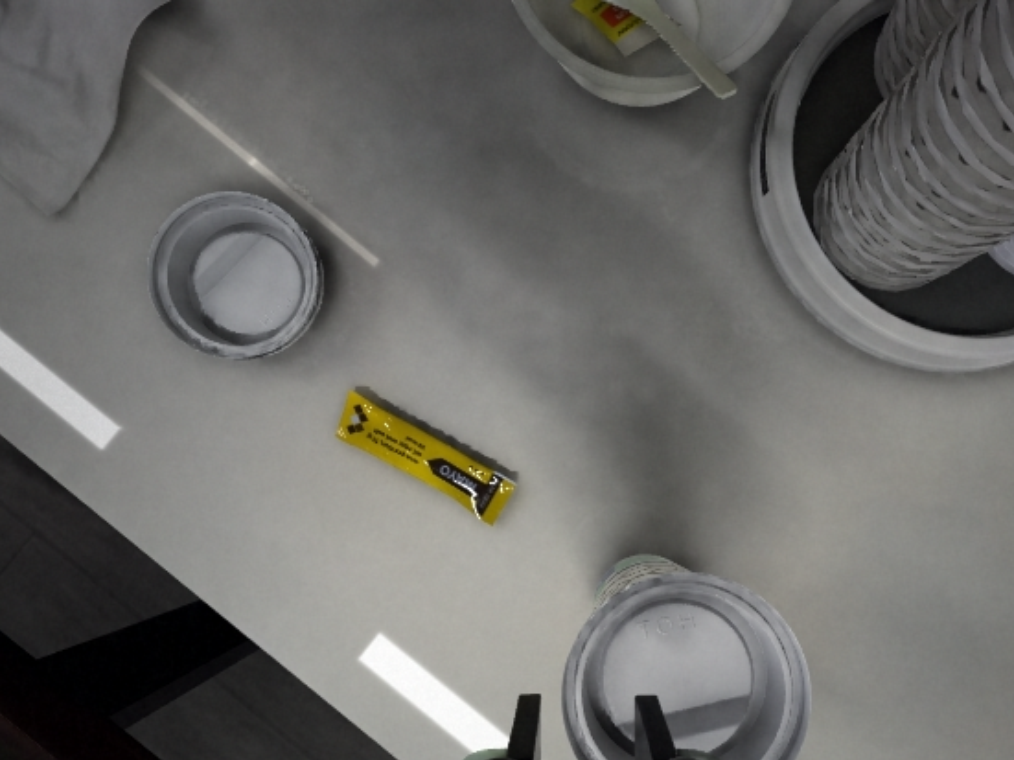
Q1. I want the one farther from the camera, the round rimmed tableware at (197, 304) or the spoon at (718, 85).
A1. round rimmed tableware

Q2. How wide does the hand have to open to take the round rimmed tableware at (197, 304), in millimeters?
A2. 91

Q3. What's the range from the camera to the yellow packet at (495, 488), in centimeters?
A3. 30

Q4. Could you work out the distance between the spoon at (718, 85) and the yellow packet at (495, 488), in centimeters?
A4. 24

